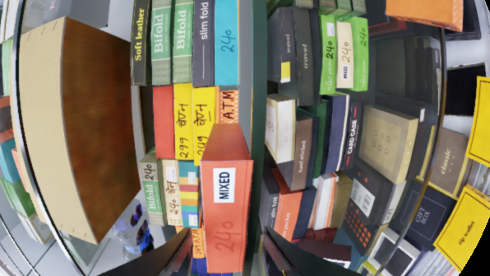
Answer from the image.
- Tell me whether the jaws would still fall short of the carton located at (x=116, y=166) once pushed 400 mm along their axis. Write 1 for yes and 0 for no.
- 0
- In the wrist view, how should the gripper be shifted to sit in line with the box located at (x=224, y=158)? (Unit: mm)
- I'd say 3 mm left and 56 mm up.
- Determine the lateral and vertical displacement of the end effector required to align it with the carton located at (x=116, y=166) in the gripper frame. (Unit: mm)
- You'd move 191 mm left and 26 mm down.
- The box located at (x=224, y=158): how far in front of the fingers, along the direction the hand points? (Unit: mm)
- Estimated 8 mm.
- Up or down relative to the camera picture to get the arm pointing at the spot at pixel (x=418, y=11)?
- That's a move up.
